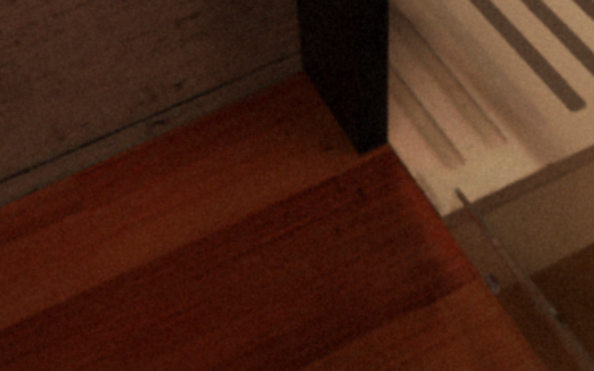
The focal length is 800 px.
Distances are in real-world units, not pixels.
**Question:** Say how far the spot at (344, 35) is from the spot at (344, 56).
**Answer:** 1.0 cm

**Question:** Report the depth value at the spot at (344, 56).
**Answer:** 26.7 cm

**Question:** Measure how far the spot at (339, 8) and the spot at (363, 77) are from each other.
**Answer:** 2.6 cm

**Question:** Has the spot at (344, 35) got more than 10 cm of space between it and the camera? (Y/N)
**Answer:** Y

